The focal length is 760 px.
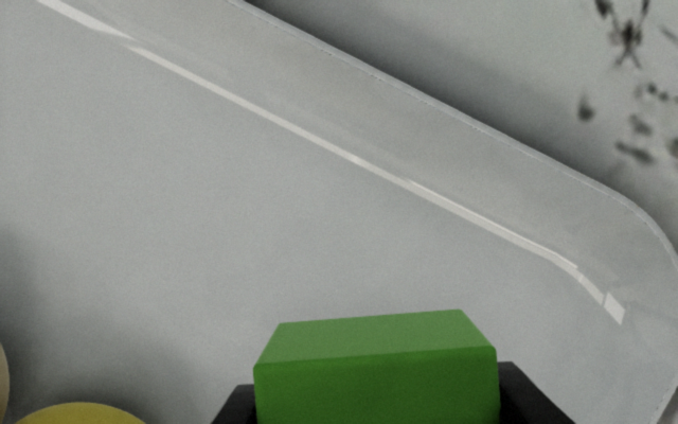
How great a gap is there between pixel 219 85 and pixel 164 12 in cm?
2.2

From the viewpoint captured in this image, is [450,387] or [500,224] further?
[500,224]

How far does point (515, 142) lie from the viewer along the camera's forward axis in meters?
0.174

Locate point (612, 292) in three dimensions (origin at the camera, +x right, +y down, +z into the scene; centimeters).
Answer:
(6.8, 2.0, 18.9)

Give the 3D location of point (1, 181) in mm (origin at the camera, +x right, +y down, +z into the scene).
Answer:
(-86, -8, 194)

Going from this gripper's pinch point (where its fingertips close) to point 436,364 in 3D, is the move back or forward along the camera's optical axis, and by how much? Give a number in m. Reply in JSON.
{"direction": "back", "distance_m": 0.021}

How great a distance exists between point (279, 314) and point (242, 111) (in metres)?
0.053

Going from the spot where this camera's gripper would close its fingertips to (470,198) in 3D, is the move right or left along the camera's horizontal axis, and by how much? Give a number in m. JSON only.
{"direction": "right", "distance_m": 0.026}

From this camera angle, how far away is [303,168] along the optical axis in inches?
7.55

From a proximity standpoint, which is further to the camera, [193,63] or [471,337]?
[193,63]

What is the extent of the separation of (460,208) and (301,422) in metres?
0.099

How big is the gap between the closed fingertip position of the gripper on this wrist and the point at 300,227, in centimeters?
7.8

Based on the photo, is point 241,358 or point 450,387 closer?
point 450,387

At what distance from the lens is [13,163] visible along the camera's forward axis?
193mm

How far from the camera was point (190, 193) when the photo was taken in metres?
0.193

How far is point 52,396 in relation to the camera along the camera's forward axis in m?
0.199

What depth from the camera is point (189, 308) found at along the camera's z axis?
19.6 centimetres

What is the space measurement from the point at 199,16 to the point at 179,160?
37 millimetres

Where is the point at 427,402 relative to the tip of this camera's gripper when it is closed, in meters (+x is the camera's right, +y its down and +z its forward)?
(0.006, -0.007, -0.021)

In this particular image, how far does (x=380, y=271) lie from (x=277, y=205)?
0.032 m

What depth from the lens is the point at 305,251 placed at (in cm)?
19.4

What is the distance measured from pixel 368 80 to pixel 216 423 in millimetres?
95

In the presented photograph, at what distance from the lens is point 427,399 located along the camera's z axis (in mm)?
102

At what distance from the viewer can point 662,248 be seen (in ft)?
0.578

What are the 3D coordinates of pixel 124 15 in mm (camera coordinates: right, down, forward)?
(-52, -48, 185)
